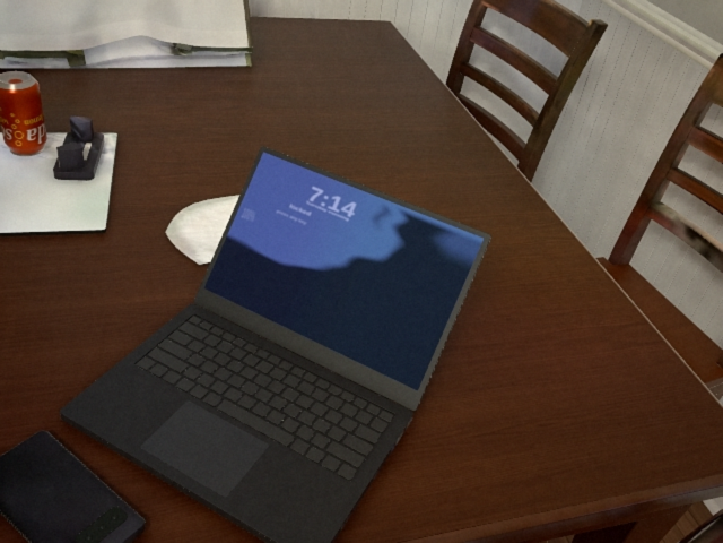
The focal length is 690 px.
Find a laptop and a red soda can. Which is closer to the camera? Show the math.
Laptop: at (240, 420), depth ≈ 76.1 cm
Red soda can: at (27, 101), depth ≈ 108.5 cm
Comparison: 76.1 < 108.5
Answer: laptop
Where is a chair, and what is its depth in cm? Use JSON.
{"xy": [550, 24], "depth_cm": 164.4}
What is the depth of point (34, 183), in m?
1.081
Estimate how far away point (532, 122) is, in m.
1.679
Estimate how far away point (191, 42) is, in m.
1.474
